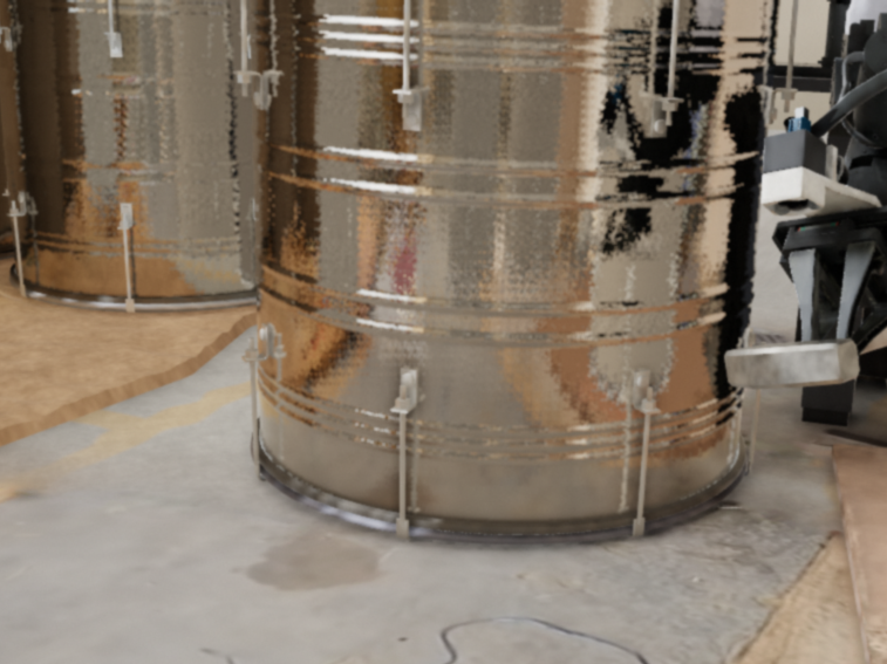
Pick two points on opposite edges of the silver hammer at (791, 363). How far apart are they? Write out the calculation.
Real span ≈ 2.8 cm
Endpoints: (790, 342), (794, 387)
Apparent span = √((794 - 790)² + (387 - 342)²) = 45 px
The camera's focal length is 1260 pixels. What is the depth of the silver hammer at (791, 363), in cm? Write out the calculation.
Distance = focal length · real span / apparent span = 1260 · 2.8 / 45 = 78.4 cm
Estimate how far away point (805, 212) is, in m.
0.790
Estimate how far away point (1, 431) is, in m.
1.164
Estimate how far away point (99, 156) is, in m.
1.537
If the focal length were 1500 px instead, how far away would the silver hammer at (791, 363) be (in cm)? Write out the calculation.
Distance = focal length · real span / apparent span = 1500 · 2.8 / 45 = 93.3 cm
